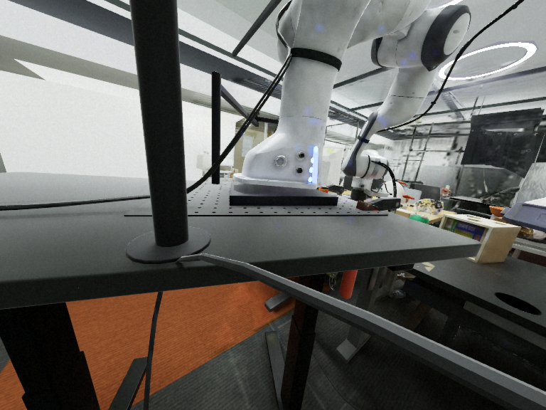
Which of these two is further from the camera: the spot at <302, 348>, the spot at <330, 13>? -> That would be the spot at <302, 348>.
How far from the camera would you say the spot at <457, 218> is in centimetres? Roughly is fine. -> It's roughly 63 cm from the lens.
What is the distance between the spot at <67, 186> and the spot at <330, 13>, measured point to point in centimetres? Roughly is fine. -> Around 60 cm.
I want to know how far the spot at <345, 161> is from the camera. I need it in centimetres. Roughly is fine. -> Depth: 70 cm.
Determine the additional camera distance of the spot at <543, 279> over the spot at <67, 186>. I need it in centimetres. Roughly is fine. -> 17 cm.
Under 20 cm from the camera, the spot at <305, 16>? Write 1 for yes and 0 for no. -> 0
